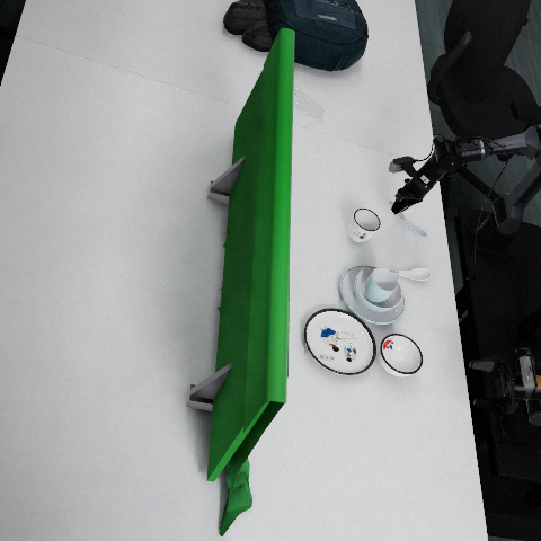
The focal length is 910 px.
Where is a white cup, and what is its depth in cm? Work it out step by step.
Position in the image: (362, 224)
Edge pixels: (356, 241), (371, 210)
Apparent size = sqrt((371 - 356)^2 + (241 - 210)^2) = 34 px
True size: about 9.2 cm
Distance = focal length * true size / apparent size = 910 * 9.2 / 34 = 246.2 cm
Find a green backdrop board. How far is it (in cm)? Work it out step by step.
Position in the image: (266, 147)
Edge pixels: (223, 535), (272, 45)
Apparent size = sqrt((272 - 223)^2 + (535 - 45)^2) = 492 px
True size: about 113.1 cm
Distance = focal length * true size / apparent size = 910 * 113.1 / 492 = 209.2 cm
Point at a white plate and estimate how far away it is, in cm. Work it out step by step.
Position in the image: (333, 334)
Edge pixels: (312, 314), (367, 369)
Apparent size = sqrt((367 - 312)^2 + (369 - 314)^2) = 78 px
True size: about 18.7 cm
Distance = focal length * true size / apparent size = 910 * 18.7 / 78 = 218.2 cm
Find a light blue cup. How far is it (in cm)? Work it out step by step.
Position in the image: (375, 284)
Edge pixels: (367, 297), (392, 272)
Apparent size = sqrt((392 - 367)^2 + (297 - 272)^2) = 35 px
True size: about 9.0 cm
Distance = focal length * true size / apparent size = 910 * 9.0 / 35 = 234.0 cm
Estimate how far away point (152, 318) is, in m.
2.027
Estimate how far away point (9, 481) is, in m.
1.688
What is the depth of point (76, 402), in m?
1.834
